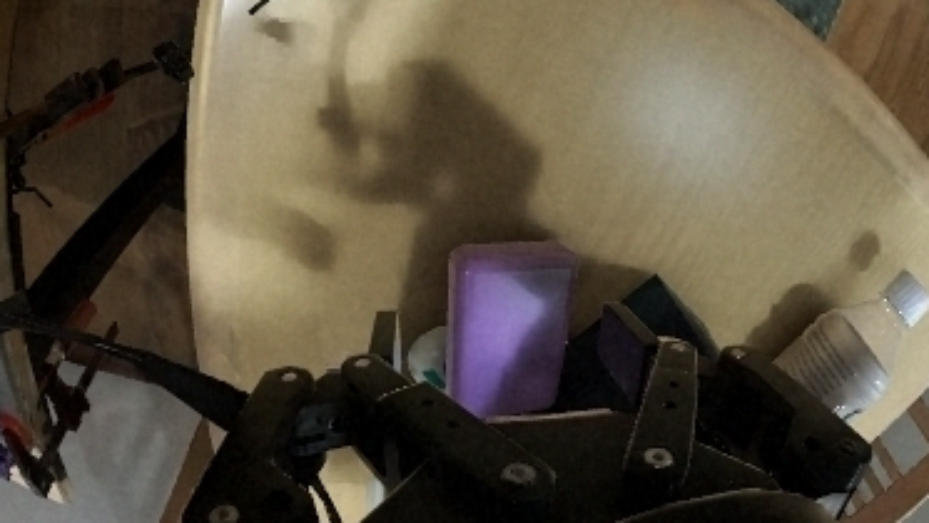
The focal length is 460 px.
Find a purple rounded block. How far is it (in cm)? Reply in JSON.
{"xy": [506, 367], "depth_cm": 18.6}
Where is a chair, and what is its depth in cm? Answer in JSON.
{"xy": [912, 494], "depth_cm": 42.9}
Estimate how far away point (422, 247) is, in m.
0.185
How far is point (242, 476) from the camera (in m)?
0.074
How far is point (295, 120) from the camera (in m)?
0.146
